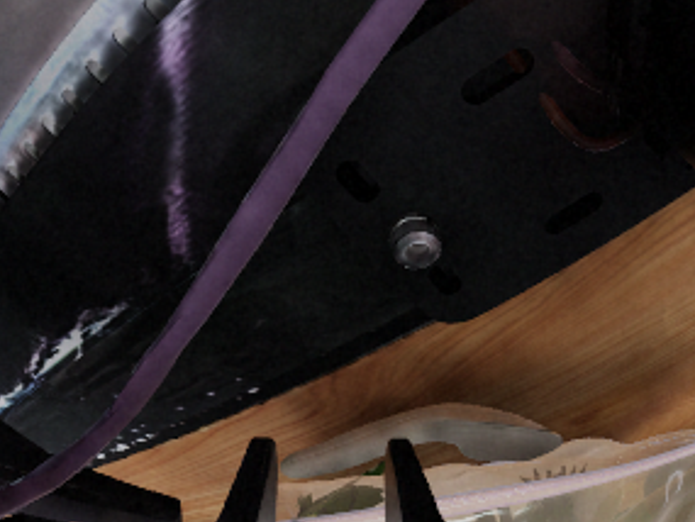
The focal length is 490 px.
Moving straight along its axis, the tool tip reaches the level of the white elongated vegetable after 3.7 centimetres.
Moving straight along its axis, the tool tip reaches the level of the point at (501, 393) after 6.7 centimetres.
The white elongated vegetable lies to the gripper's right.
